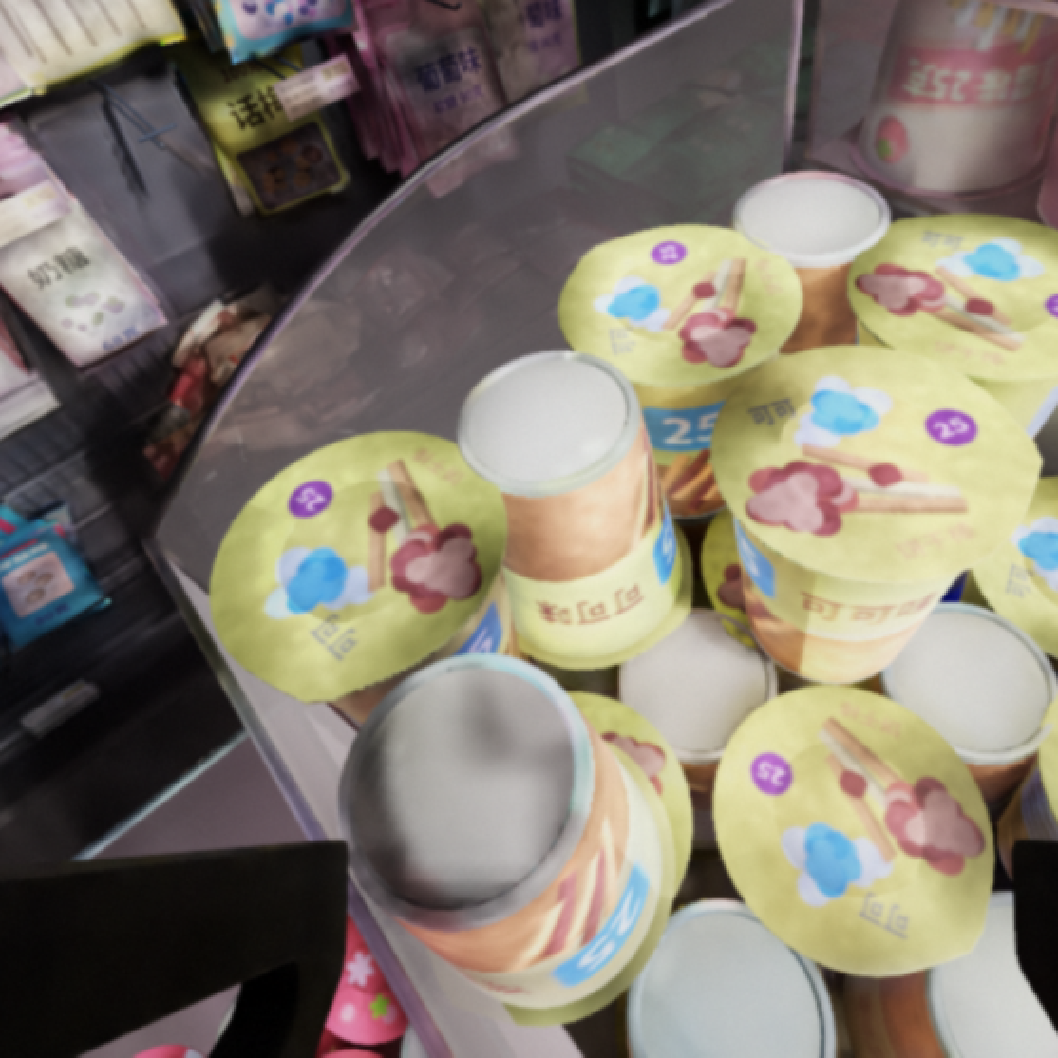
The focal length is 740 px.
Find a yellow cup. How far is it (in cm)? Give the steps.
Pixel: (380, 599)
Opposite edges: (218, 637), (507, 517)
Span in the image = √((507 - 218)² + (637 - 517)²) = 313 px
True span ≈ 6.8 cm
Distance from the camera = focal length × true span / span in the image = 740 × 6.8 / 313 = 16.1 cm
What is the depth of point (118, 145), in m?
1.09
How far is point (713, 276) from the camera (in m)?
0.22
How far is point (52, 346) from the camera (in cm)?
118.3
